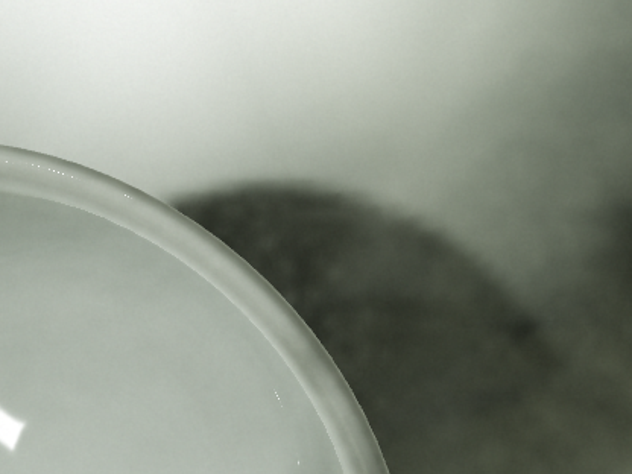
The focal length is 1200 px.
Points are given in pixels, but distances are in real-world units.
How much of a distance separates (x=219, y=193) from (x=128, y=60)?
0.102 feet

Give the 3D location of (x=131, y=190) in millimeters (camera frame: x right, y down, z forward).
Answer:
(-22, -5, 140)

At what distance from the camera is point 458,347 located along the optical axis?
0.235 meters

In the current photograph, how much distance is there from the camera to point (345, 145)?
9.13 inches

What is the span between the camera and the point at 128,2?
233 mm

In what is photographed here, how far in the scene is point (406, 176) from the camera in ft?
0.758

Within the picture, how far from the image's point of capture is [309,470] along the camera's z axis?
18.8 centimetres

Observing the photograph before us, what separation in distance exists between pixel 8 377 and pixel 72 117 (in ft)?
0.209

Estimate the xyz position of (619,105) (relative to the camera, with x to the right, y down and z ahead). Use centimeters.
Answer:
(5.3, -2.3, 22.3)

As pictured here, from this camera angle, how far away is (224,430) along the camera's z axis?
0.625ft

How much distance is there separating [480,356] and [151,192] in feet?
0.234

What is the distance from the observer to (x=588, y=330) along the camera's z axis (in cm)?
23.0

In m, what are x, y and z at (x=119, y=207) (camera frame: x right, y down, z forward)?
(-0.023, -0.003, 0.140)

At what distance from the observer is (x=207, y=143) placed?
235 millimetres

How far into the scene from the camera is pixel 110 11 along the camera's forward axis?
23.3 centimetres
